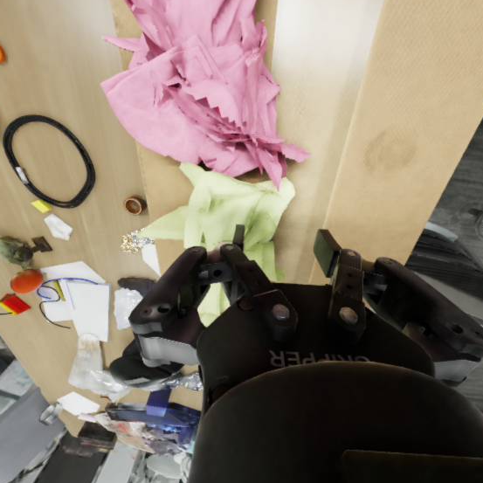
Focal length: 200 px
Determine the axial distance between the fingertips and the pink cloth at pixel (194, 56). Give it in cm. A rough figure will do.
Something like 2 cm.

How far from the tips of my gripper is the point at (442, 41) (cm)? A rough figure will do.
22 cm in a straight line.

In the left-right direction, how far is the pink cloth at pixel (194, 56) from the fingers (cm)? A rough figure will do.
6 cm to the left to line up with the pink cloth at pixel (194, 56).

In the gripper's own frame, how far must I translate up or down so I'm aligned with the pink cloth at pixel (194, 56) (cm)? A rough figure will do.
For the arm to point straight at the pink cloth at pixel (194, 56), its up/down shift in the gripper's frame is 12 cm up.

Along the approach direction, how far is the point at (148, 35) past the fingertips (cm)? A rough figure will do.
The point at (148, 35) is 1 cm ahead.

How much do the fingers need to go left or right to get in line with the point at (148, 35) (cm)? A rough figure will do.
That's 9 cm to the left.

